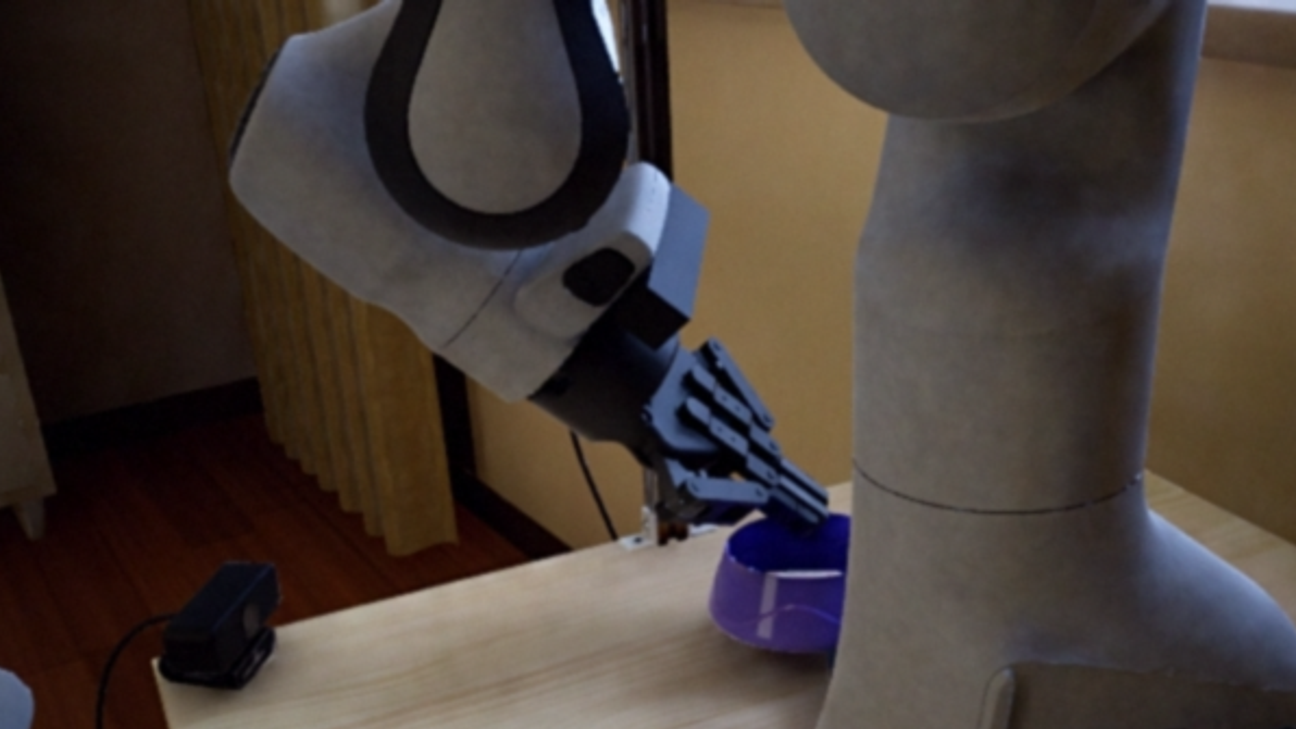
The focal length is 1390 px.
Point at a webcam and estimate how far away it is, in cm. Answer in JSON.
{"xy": [225, 625], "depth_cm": 69.9}
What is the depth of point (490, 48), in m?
0.498
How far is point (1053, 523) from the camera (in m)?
0.498
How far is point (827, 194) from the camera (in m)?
1.438
